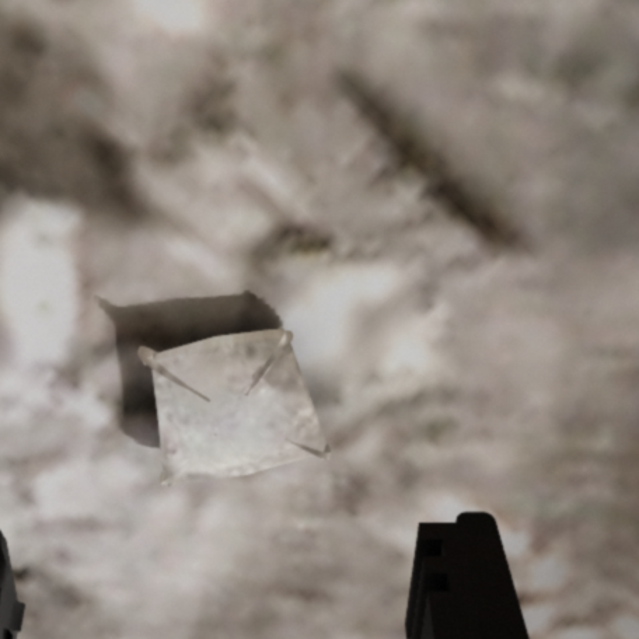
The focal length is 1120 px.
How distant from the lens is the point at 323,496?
0.151 m

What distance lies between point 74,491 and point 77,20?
6.2 centimetres

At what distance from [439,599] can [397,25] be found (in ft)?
0.225

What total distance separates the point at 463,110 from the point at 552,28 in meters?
0.014

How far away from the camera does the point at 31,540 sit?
0.508 feet

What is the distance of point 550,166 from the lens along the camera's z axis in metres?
0.139

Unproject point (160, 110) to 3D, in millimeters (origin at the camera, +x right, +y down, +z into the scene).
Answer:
(-19, -25, 134)

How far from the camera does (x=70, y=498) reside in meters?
0.152

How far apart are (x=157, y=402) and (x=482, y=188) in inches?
1.90

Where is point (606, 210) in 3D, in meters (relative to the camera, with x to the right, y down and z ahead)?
(0.035, -0.013, 0.139)

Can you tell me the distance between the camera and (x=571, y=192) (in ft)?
0.459

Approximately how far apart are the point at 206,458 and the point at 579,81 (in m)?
0.064

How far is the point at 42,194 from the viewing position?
5.37 inches

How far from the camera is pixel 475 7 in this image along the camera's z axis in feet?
0.433

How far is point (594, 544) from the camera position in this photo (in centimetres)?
15.4

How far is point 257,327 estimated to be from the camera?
142 millimetres

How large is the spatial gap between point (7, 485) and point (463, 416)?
6.3 cm

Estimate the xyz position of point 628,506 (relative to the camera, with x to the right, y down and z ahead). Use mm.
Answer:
(42, 25, 151)
